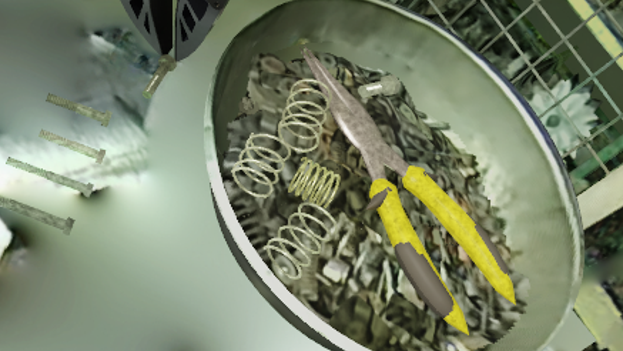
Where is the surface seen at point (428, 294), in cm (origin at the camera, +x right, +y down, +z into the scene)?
(6.2, 6.4, 45.1)

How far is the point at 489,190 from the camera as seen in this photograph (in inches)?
22.29

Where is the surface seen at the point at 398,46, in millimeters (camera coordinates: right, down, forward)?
(58, -87, 561)

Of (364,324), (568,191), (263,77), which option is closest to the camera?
(364,324)

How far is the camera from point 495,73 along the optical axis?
22.05 inches

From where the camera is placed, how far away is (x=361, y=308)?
0.448 m

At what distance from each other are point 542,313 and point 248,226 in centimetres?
18.1

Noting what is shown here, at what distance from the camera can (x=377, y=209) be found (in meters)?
0.475

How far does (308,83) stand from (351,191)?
0.075 metres

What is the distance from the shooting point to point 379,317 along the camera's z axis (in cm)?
45.2

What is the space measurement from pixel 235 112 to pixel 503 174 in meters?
0.192

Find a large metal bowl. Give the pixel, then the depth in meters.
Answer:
[501,124], 0.567 meters

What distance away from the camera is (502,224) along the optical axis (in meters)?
0.555

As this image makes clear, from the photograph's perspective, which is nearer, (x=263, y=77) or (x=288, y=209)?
(x=288, y=209)

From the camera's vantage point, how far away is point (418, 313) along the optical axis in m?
0.464

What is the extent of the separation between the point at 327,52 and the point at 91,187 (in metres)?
0.196

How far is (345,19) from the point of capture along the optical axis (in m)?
0.538

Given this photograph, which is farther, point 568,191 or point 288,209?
point 568,191
